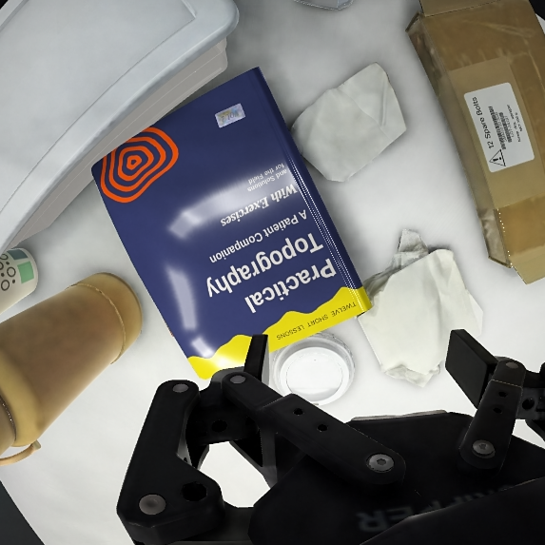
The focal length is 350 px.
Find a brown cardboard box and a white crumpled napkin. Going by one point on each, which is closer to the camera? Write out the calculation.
Brown cardboard box: at (511, 81), depth ≈ 25.4 cm
White crumpled napkin: at (418, 294), depth ≈ 34.8 cm
Comparison: 25.4 < 34.8
Closer to the camera: brown cardboard box
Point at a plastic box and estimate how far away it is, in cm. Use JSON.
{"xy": [130, 124], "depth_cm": 25.7}
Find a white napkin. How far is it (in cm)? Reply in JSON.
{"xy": [357, 117], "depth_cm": 31.6}
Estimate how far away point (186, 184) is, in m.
0.29
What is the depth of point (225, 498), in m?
0.43
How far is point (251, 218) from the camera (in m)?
0.30
